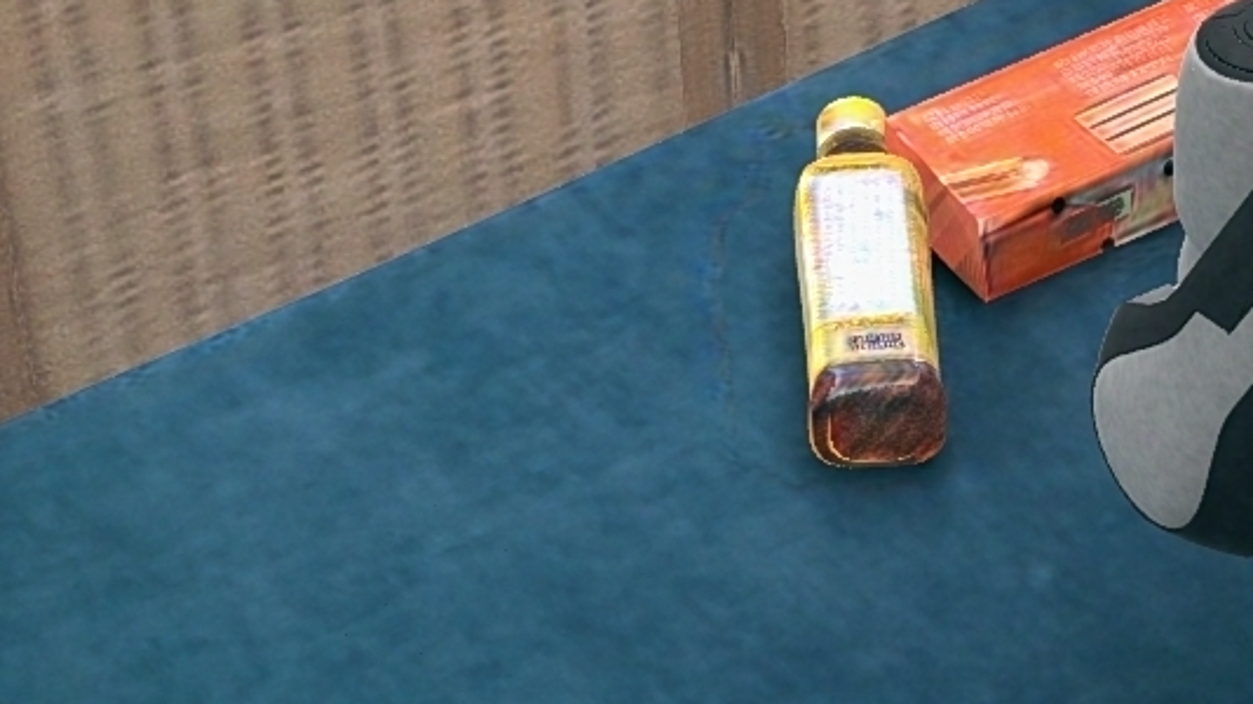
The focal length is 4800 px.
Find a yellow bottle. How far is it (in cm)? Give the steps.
Pixel: (878, 421)
Endpoints: (802, 304), (933, 294)
Span in the image = sqrt((933 - 802)**2 + (304 - 294)**2) = 131 px
Real span ~ 5.9 cm
Depth = focal length * real span / span in the image = 4800 * 5.9 / 131 = 216.2 cm
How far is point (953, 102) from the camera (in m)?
2.27
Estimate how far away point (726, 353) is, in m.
2.23
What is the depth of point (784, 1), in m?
3.05
